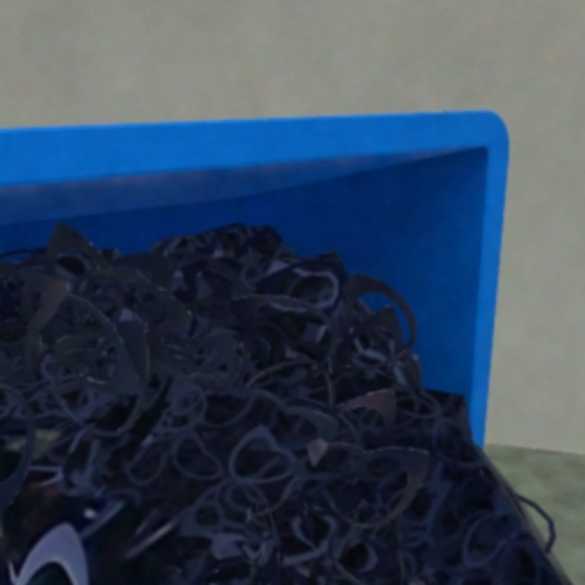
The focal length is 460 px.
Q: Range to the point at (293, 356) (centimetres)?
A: about 34.9 centimeters
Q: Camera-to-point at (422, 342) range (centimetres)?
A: about 39.2 centimeters
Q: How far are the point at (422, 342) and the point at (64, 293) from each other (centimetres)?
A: about 27.4 centimeters
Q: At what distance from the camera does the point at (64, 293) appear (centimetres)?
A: about 25.5 centimeters
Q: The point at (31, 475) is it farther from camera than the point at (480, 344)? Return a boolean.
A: false
